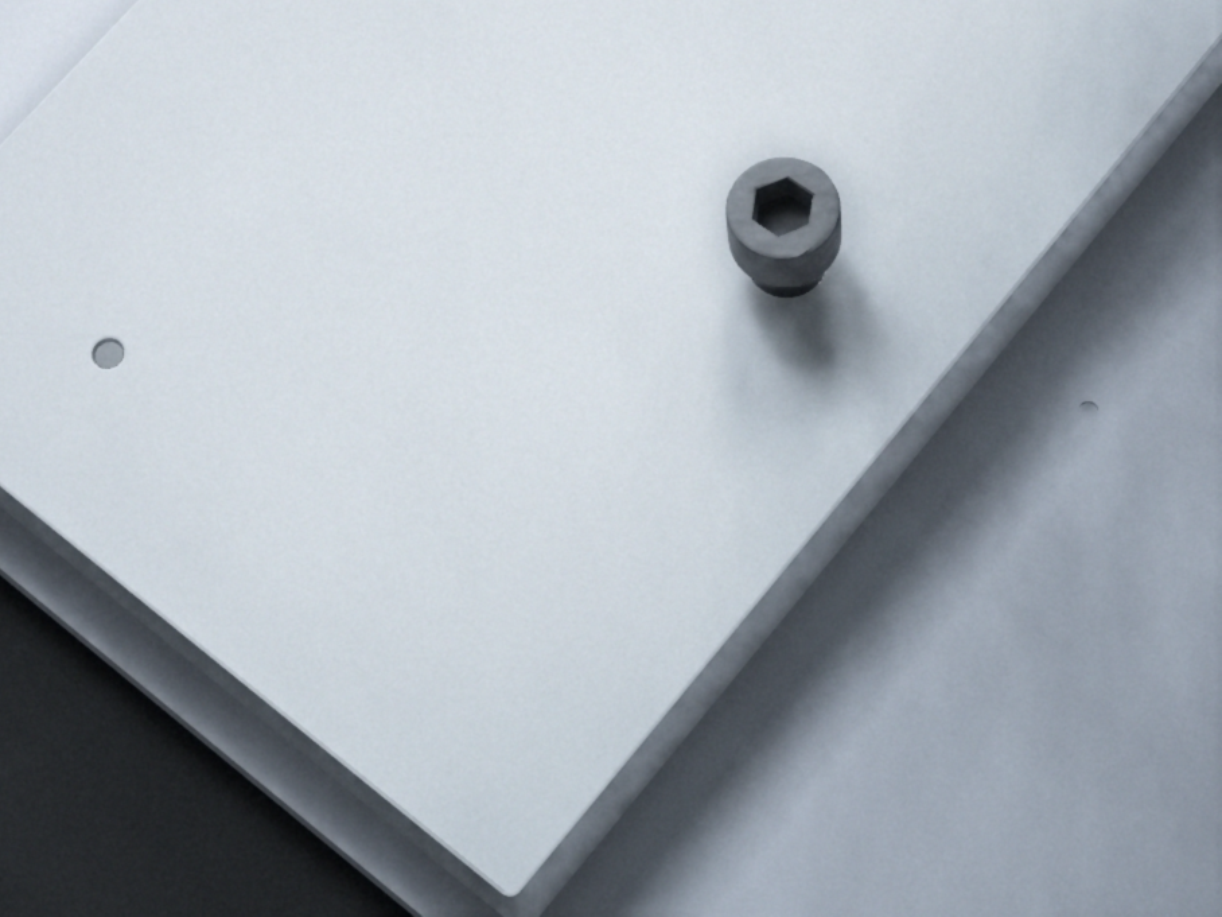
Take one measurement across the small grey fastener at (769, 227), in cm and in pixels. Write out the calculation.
Actual size ~ 1.2 cm
Edges: (726, 227), (841, 227)
Apparent size = 841 - 726 = 115 px
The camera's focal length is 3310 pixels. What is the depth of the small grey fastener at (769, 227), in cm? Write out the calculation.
Depth = focal length * actual size / apparent size = 3310 * 1.2 / 115 = 34.5 cm
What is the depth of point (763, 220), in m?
0.360
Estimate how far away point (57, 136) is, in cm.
38.4
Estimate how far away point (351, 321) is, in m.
0.370
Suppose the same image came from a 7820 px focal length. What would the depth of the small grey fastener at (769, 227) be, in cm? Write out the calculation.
Depth = focal length * actual size / apparent size = 7820 * 1.2 / 115 = 81.6 cm
